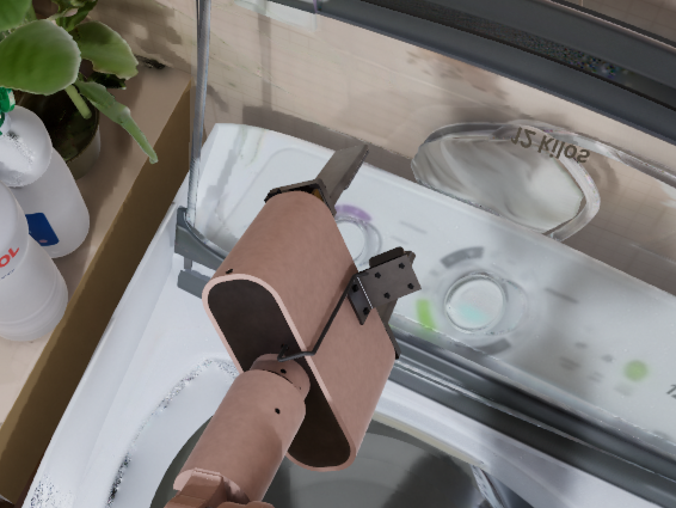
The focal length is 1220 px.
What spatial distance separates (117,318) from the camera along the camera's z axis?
1190mm

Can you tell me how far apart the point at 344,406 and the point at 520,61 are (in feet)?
0.942

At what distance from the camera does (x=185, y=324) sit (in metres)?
1.238

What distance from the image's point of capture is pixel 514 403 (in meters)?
1.178

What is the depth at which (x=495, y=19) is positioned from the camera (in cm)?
85.0

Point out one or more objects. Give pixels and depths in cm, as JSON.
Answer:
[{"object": "translucent white bottle", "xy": [26, 275], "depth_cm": 109.6}]

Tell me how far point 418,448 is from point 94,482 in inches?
25.23

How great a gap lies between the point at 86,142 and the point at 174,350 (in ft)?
0.749

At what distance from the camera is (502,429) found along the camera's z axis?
1.186m

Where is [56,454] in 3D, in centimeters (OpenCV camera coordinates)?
(-27.2, 19.4, 116.2)

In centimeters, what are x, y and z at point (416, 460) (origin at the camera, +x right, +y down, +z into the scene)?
(11.1, 29.2, 172.3)

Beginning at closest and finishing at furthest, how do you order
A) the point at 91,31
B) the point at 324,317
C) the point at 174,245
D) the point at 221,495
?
the point at 221,495 < the point at 324,317 < the point at 91,31 < the point at 174,245

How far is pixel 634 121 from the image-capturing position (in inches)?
33.87

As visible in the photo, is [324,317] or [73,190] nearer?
[324,317]

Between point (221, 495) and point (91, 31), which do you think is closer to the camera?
point (221, 495)

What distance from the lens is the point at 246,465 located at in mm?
644

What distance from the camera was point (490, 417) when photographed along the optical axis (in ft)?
3.891

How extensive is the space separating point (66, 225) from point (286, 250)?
1.727 ft
